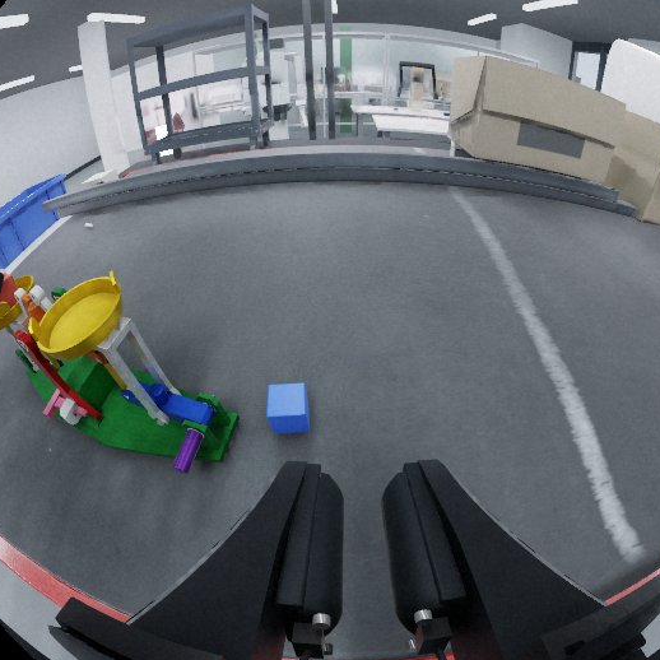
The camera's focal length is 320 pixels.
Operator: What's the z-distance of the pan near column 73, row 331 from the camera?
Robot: roughly 20.1 cm
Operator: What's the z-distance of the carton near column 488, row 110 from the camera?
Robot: roughly 58.8 cm
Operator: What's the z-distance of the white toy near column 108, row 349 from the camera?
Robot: roughly 19.4 cm
